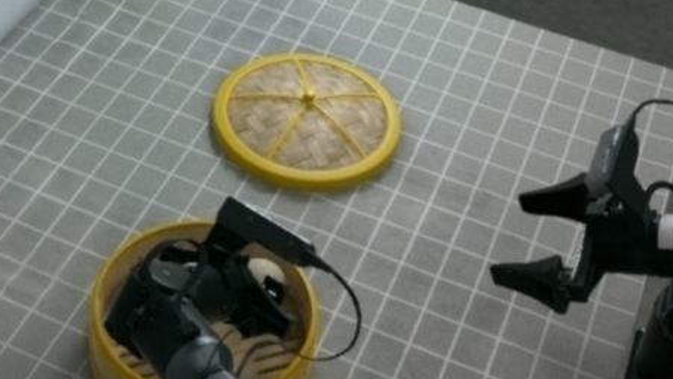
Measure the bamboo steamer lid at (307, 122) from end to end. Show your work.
Physical size ≈ 21.7 cm
Opposite edges: (214, 122), (399, 122)
Size in the image = 399 - 214 = 185 px
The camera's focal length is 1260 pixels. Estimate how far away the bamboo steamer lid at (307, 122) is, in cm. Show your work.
Depth = focal length · physical size / size in the image = 1260 · 21.7 / 185 = 147.8 cm
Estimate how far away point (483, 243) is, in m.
1.36
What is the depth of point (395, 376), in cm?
122.1
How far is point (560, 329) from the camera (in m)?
1.27
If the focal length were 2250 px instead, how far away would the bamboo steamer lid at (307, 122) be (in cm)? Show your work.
Depth = focal length · physical size / size in the image = 2250 · 21.7 / 185 = 263.9 cm
